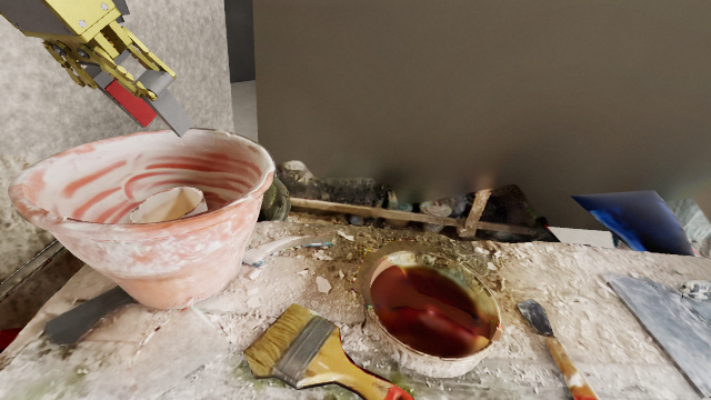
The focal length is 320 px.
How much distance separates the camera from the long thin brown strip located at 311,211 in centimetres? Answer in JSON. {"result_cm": 179.8}
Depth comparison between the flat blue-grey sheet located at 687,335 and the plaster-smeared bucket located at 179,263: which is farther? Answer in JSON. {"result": "flat blue-grey sheet"}
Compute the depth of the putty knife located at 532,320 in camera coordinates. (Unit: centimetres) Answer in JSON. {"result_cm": 50.0}
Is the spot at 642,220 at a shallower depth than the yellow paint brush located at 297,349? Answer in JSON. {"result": false}
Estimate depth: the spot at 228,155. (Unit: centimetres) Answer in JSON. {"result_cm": 50.6}
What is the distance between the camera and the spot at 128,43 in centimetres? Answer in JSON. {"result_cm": 27.6}
